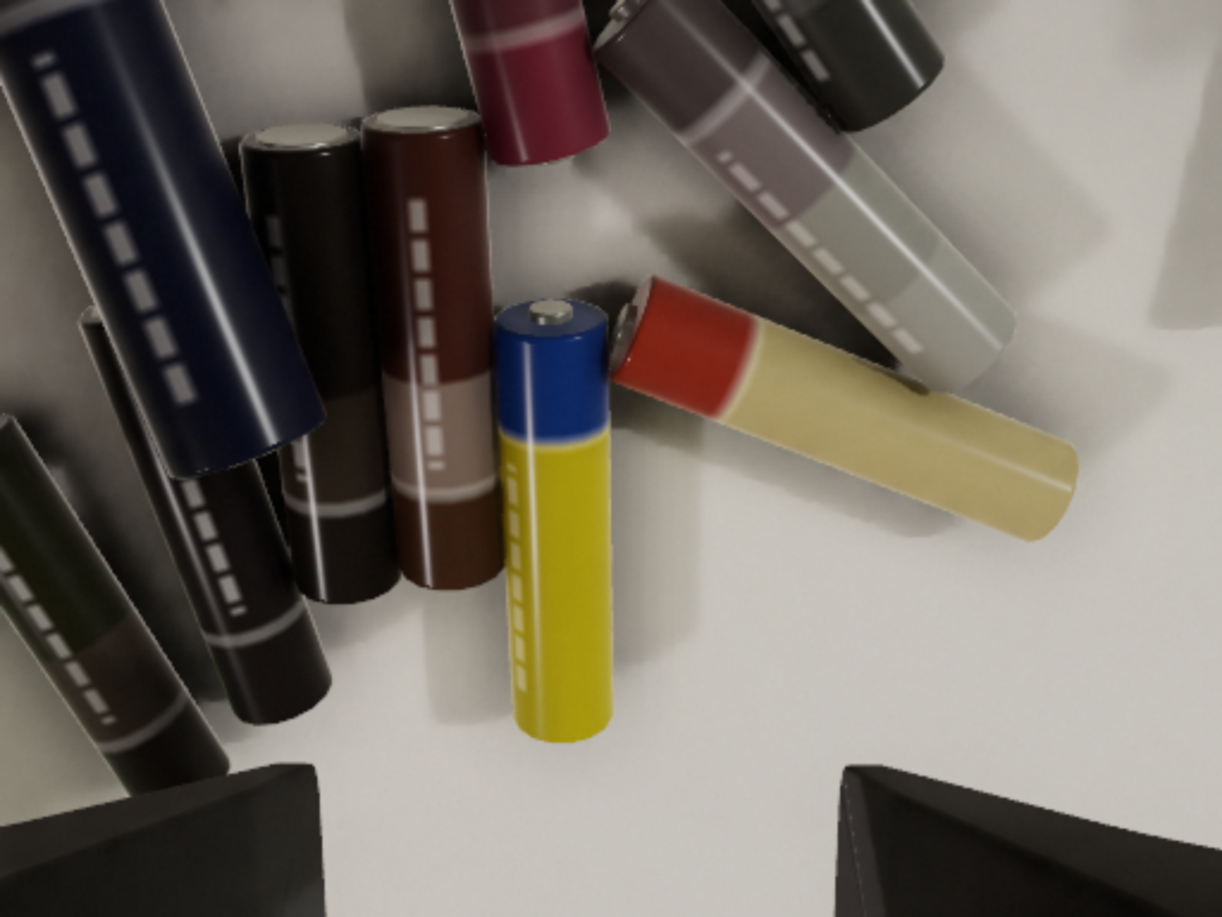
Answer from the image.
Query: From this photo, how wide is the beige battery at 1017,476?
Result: That'd be about 1.0 cm.
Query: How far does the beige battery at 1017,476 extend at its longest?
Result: Around 4.4 cm, longest side.
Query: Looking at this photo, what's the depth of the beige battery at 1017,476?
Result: Roughly 13.3 cm.
